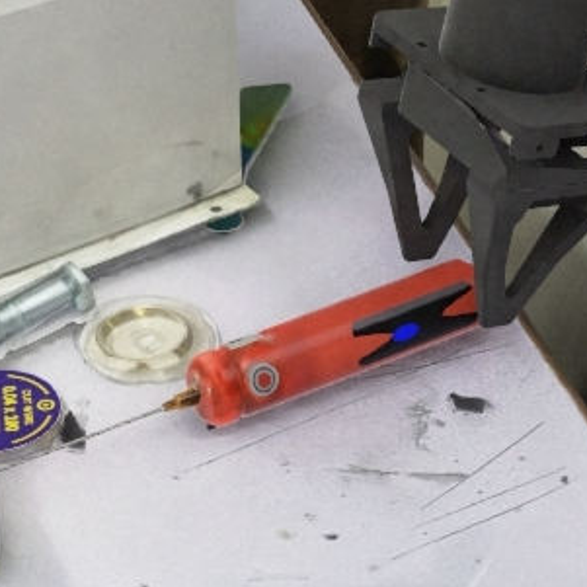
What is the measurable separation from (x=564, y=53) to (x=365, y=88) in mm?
90

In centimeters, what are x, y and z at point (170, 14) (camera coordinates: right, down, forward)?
(-4.9, -11.1, 98.2)

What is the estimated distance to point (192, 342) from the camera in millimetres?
977

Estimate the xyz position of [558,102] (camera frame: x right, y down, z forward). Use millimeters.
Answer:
(98, -71, 912)

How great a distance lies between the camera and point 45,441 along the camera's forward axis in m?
0.926

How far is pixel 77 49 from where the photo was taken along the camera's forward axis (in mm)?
966

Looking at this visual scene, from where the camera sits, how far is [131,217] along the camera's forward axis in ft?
3.368

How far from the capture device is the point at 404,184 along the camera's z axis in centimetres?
97.9

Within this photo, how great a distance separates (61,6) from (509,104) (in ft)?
0.591

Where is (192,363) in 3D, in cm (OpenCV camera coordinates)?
(-3.8, 2.6, 93.2)

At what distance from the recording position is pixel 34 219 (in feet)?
3.275

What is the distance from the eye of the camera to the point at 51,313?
97.1 centimetres

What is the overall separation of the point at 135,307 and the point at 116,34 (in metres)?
0.110

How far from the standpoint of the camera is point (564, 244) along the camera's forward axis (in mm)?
948

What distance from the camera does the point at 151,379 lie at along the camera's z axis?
0.958 m

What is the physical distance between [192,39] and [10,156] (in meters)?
0.088
